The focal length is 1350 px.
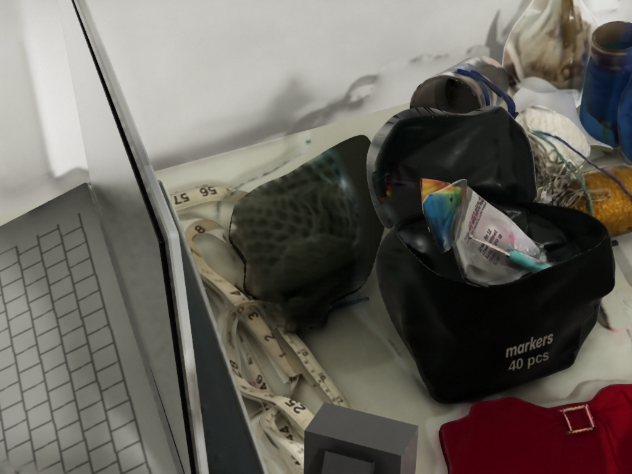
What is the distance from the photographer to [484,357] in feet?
3.142

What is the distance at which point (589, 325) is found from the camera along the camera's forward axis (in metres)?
0.999

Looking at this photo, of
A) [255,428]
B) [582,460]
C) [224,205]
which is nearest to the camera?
[582,460]

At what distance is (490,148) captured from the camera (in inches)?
41.04

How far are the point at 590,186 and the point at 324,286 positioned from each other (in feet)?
0.746

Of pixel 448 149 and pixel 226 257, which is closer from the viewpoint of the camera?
pixel 448 149

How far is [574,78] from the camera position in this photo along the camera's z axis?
1180mm

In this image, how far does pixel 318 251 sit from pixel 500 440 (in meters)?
0.208

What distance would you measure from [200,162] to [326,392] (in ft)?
1.004

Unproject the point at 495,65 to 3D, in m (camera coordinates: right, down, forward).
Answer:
(0.157, -0.150, 1.183)

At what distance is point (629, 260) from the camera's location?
108.0 cm

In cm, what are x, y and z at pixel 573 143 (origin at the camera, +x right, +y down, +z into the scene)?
(21.0, -7.6, 110.6)

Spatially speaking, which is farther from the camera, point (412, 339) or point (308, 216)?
point (308, 216)

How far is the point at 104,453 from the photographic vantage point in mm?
869

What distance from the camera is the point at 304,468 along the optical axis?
0.564 metres

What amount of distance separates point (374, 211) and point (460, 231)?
177mm

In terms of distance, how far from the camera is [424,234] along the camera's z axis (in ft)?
3.293
